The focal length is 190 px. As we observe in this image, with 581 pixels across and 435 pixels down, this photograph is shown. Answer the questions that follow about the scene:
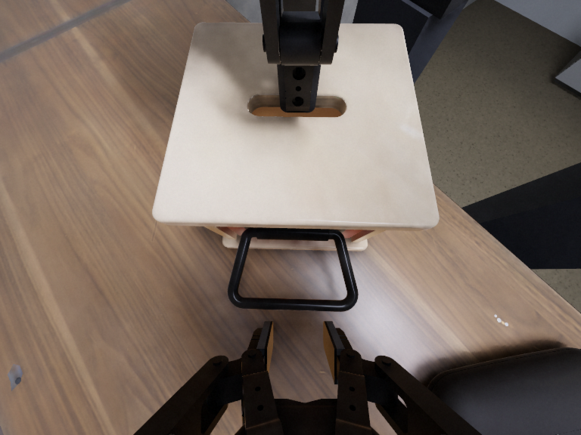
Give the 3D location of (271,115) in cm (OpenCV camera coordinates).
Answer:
(-1.9, -10.3, 19.3)

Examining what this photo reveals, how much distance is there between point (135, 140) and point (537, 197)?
697 millimetres

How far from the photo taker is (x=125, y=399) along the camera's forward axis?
0.17m

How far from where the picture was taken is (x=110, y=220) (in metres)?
0.21

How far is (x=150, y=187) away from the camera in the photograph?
22.5cm

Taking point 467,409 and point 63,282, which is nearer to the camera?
point 467,409

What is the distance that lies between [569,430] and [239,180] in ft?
0.91

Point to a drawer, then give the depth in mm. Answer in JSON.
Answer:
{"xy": [341, 306], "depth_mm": 147}

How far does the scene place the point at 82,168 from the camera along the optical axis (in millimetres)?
233

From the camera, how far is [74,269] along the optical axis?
20.0 cm

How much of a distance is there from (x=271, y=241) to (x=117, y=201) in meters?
0.18

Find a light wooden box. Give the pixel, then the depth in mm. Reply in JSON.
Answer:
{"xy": [226, 148], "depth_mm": 110}

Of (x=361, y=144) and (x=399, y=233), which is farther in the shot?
(x=399, y=233)

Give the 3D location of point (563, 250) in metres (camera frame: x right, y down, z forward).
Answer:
(0.515, 0.062, 0.363)

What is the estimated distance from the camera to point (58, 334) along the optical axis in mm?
184

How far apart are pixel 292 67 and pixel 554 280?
1.71 metres

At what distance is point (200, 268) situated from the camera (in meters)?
0.20

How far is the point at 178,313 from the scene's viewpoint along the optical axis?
18.8 cm
